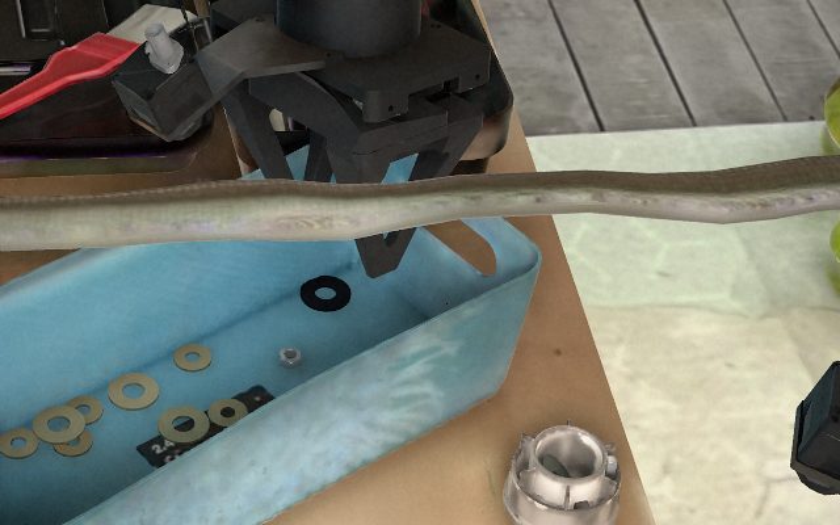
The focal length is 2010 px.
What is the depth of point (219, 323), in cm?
92.9
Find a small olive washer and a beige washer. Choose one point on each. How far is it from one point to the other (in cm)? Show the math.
Small olive washer: at (225, 423), depth ≈ 88.1 cm
Beige washer: at (164, 419), depth ≈ 88.0 cm
Gap across the image ≈ 2.6 cm
Depth gap = 88.1 - 88.0 = 0.1 cm
Straight-line distance = sqrt(gap across the image^2 + depth gap^2) = sqrt(2.6^2 + 0.1^2) = 2.6 cm
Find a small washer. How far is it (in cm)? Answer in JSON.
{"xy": [92, 416], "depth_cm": 87.8}
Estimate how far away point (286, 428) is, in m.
0.805
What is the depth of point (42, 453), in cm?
86.1
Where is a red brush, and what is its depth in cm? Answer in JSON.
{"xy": [105, 53], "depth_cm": 96.4}
